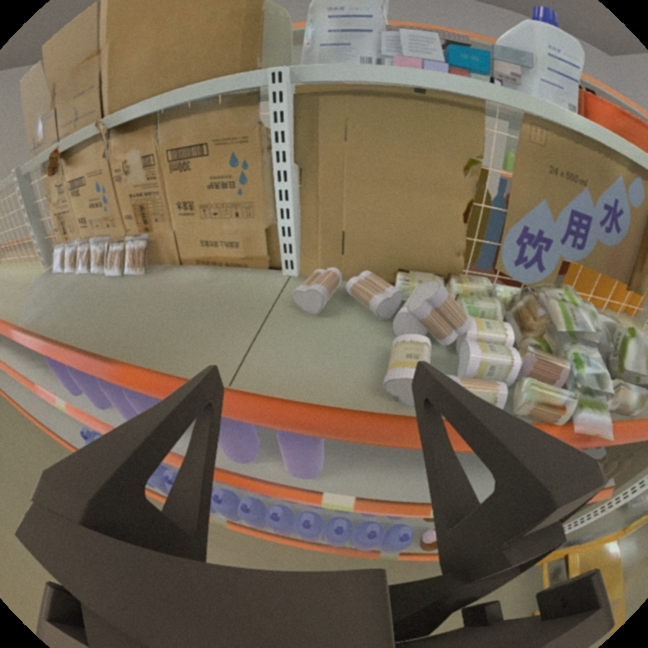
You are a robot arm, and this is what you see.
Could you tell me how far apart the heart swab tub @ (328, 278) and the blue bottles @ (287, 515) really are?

701 millimeters

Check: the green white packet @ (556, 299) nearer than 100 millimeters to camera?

No

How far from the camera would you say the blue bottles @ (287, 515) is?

728 millimeters

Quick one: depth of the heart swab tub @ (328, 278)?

446 millimeters

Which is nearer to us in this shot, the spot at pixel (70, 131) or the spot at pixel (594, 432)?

The spot at pixel (594, 432)

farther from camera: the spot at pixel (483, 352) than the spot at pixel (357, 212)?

No

